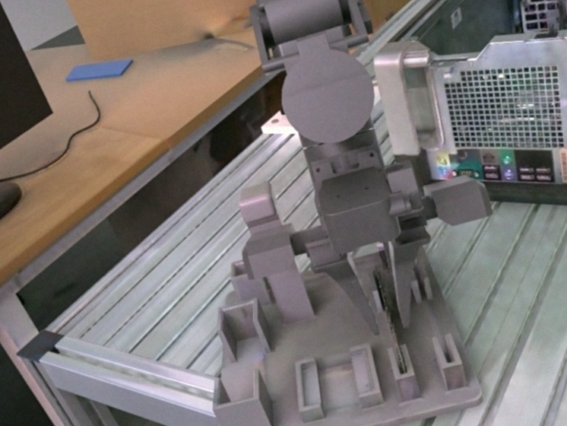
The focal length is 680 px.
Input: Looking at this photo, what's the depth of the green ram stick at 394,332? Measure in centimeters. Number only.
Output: 54.6
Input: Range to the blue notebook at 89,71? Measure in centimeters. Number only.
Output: 201.5
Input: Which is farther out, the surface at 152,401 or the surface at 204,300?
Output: surface at 204,300
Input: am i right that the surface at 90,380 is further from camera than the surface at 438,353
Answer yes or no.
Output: Yes.
